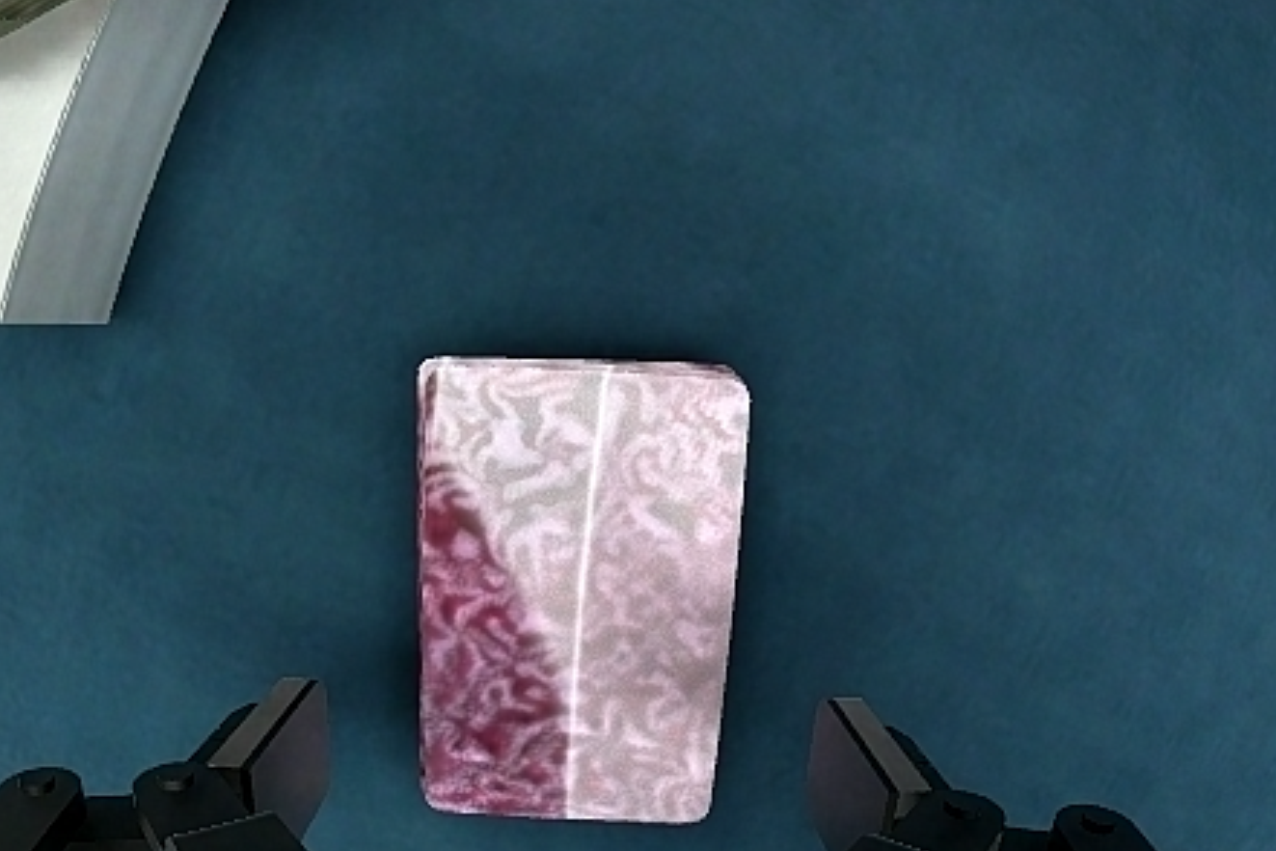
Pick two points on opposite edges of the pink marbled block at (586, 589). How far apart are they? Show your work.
Actual size ≈ 5.8 cm
Endpoints: (419, 586), (734, 592)
Size in the image = √((734 − 419)² + (592 − 586)²) = 315 px
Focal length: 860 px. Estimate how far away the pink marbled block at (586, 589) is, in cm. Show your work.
Depth = focal length × actual size / size in the image = 860 × 5.8 / 315 = 15.8 cm
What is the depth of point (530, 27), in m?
0.142
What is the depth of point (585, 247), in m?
0.152
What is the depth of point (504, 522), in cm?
15.3
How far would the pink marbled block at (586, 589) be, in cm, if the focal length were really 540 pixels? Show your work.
Depth = focal length × actual size / size in the image = 540 × 5.8 / 315 = 9.9 cm
